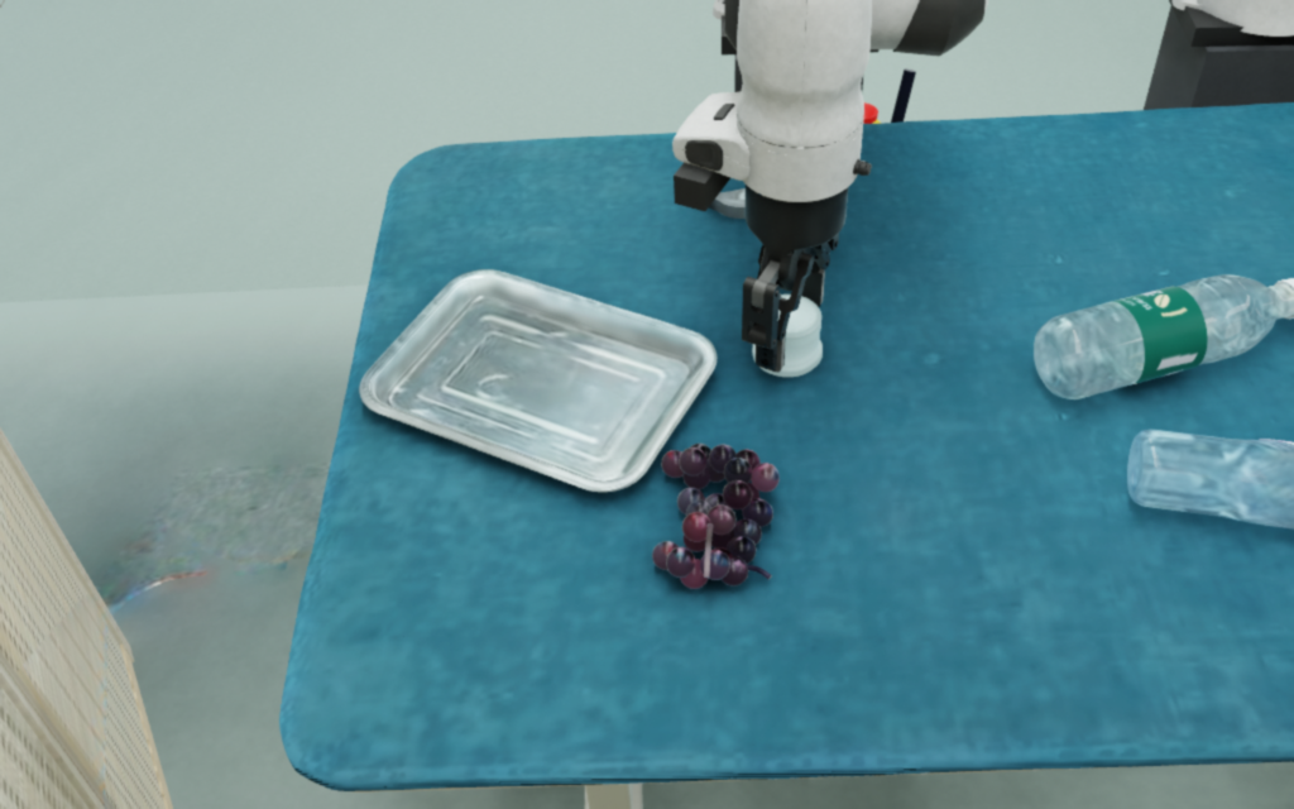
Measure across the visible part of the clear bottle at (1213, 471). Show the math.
Real size ≈ 5.5 cm
Endpoints: (1208, 514), (1218, 437)
Apparent size = √((1218 − 1208)² + (514 − 437)²) = 78 px
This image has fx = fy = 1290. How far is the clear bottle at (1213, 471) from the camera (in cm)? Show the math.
Depth = focal length × real size ÷ apparent size = 1290 × 5.5 ÷ 78 = 91.0 cm
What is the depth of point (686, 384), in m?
1.046
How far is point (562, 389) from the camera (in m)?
1.051
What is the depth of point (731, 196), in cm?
120.4
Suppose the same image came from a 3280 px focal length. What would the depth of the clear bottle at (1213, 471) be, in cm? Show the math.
Depth = focal length × real size ÷ apparent size = 3280 × 5.5 ÷ 78 = 231.3 cm
